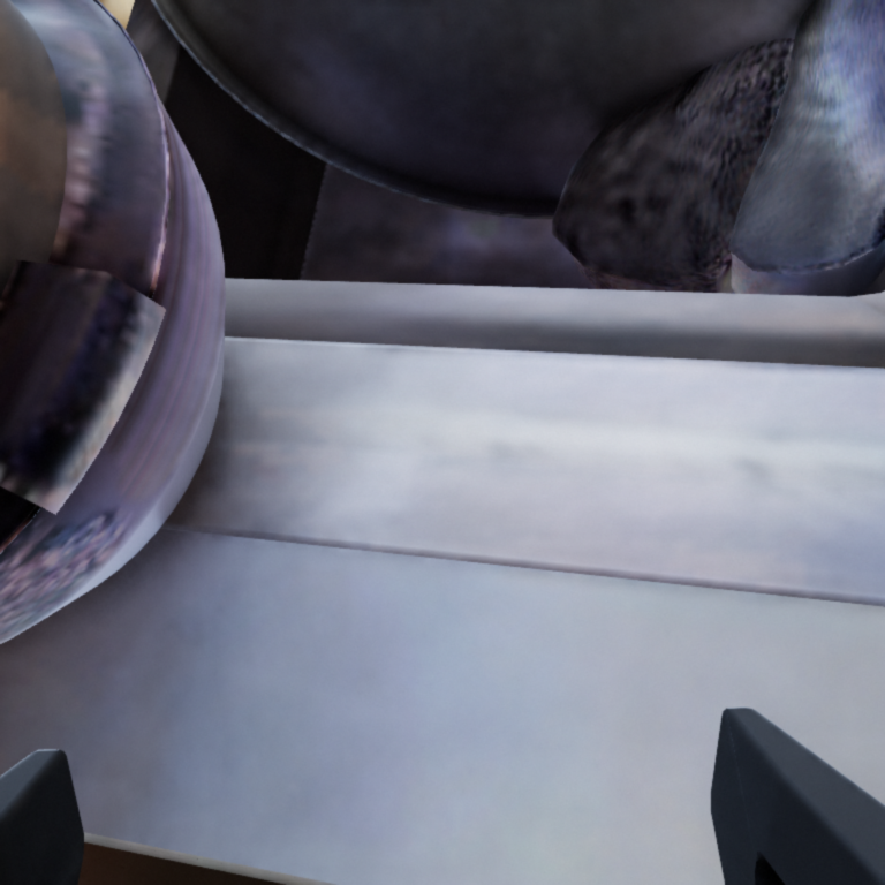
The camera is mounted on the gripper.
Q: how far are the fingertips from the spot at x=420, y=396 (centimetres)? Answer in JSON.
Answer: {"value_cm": 12.7}
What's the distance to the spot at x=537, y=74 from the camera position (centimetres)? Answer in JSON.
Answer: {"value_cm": 26.2}
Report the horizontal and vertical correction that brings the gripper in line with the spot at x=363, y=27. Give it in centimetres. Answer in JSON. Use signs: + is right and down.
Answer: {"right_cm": -1.0, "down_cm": -5.4}
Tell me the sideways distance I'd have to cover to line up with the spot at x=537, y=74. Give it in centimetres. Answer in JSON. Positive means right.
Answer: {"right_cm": 3.2}
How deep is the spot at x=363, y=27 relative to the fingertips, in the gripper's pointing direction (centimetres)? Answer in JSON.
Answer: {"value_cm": 19.4}
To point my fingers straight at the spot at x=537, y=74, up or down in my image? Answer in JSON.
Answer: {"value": "up"}
